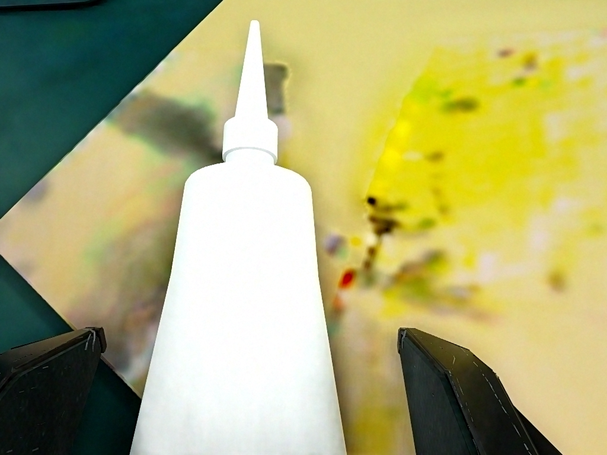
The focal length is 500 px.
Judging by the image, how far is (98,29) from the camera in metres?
0.160

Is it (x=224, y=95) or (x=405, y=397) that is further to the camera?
(x=224, y=95)

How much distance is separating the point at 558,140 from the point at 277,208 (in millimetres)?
86

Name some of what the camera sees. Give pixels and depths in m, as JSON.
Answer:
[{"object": "white glue tube", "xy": [260, 394], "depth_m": 0.087}]

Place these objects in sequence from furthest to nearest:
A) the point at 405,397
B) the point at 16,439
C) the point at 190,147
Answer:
the point at 190,147, the point at 405,397, the point at 16,439

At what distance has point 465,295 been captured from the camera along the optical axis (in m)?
0.119

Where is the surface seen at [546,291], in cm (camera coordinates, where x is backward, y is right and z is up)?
(-11.9, 5.8, -1.5)

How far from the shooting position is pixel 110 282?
0.396 feet

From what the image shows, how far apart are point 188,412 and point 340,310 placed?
4.4cm

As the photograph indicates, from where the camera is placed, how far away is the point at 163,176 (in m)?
0.132

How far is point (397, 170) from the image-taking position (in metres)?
0.132

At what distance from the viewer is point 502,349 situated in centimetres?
11.4

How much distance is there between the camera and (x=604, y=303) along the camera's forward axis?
0.387ft

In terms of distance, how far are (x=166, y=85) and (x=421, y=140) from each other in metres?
0.074

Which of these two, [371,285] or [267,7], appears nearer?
[371,285]

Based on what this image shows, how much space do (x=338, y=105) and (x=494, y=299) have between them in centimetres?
6.7

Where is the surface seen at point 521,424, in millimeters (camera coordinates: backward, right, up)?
(-65, 29, -26)

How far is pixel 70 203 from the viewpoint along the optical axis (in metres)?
0.129
